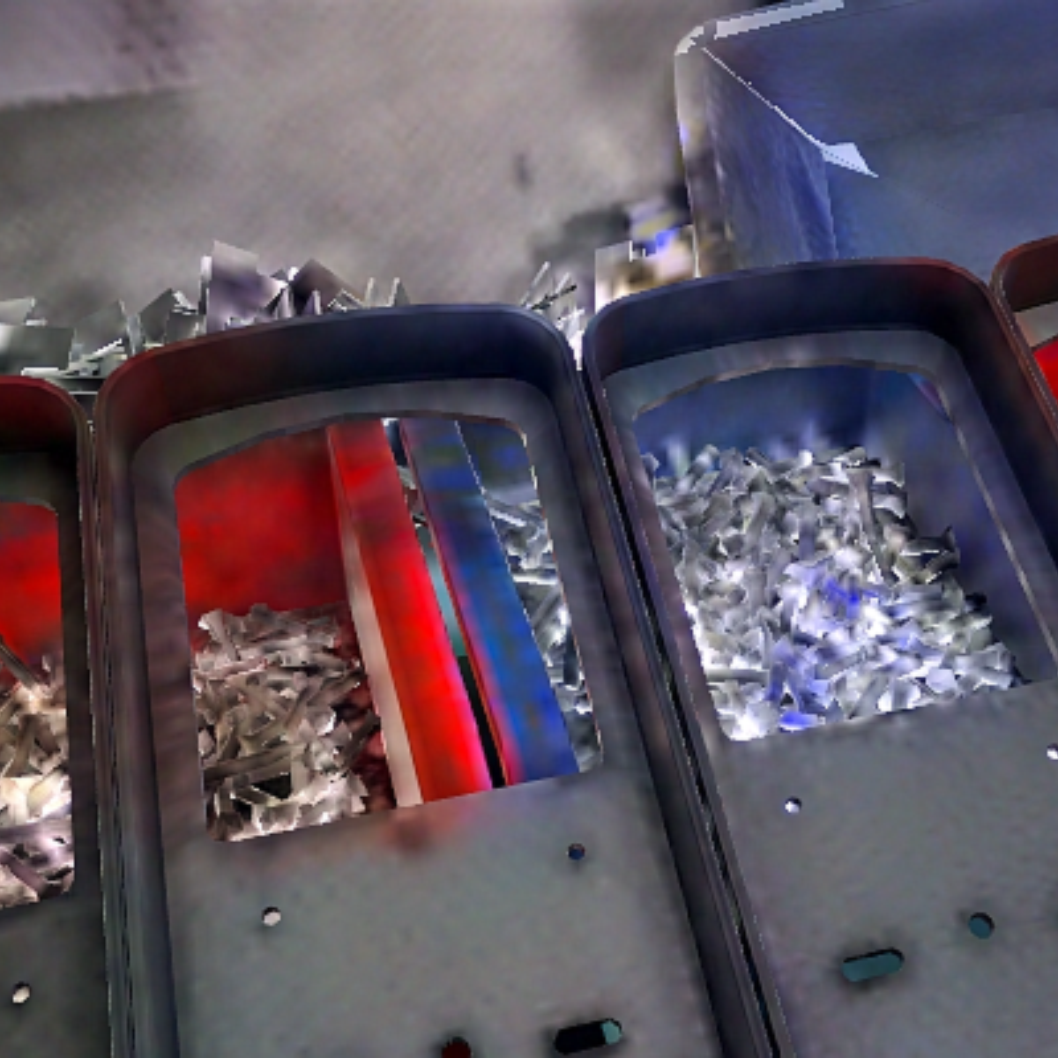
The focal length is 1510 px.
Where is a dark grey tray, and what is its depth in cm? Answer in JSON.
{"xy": [334, 977], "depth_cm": 20.0}
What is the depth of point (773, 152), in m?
0.43
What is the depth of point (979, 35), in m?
0.42
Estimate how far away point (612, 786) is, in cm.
21.8
